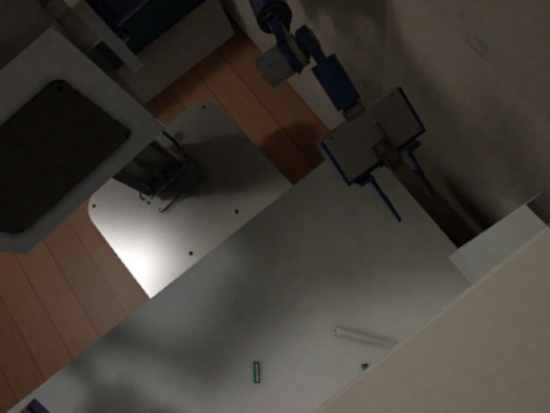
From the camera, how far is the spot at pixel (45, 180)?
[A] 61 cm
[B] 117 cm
A
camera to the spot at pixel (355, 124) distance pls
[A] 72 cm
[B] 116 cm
A
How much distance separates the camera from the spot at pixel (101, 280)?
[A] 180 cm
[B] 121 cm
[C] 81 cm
A
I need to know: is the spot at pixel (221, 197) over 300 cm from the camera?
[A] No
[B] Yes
A
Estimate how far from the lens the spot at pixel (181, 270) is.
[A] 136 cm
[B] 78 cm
A
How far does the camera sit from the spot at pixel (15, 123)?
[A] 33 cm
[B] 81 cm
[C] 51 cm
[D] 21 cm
C
